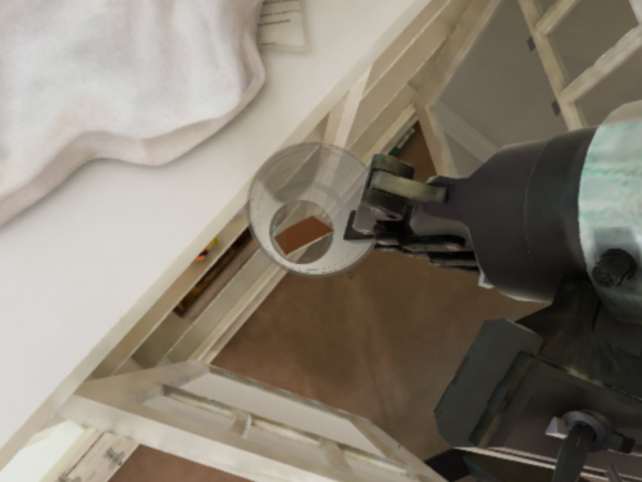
Prompt: What's the camera's distance to the surface at x=423, y=26?
Response: 916 mm

Prompt: Which object, the surface at x=390, y=363 or the surface at x=177, y=67, has more distance to the camera?
Response: the surface at x=390, y=363

Prompt: camera to the surface at x=60, y=258 distance pls
Response: 406 mm

Prompt: How much more depth does the surface at x=158, y=414 have than the surface at x=450, y=210?
Response: 284 mm

